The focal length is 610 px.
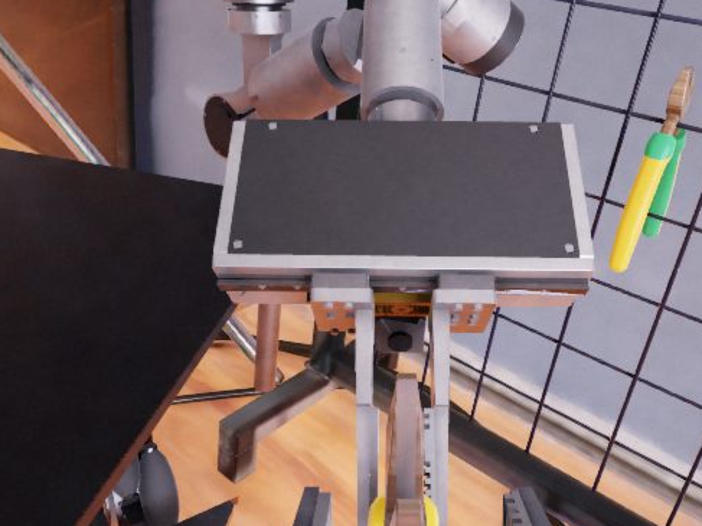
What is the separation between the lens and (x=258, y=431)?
0.656m

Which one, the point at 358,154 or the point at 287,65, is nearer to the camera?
the point at 358,154

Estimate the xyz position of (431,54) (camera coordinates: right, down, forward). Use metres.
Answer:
(0.042, -0.108, 0.310)

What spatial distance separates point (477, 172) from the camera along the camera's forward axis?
272 millimetres

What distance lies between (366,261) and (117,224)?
0.797 feet

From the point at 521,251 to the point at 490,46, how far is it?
189 mm

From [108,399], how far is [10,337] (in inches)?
2.78

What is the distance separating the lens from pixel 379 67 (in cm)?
30.4

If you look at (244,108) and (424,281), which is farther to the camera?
(244,108)

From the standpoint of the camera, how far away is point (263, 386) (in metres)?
0.569

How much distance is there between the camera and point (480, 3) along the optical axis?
36.6 cm

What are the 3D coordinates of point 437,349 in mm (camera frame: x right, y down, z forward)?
(36, 35, 250)

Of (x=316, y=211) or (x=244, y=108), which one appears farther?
(x=244, y=108)

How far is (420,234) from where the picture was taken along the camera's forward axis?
26.0cm

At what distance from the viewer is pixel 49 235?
404 mm

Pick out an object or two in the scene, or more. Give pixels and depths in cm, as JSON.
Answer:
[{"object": "chrome stand", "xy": [52, 108], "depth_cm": 67.8}]

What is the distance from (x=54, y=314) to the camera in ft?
1.067
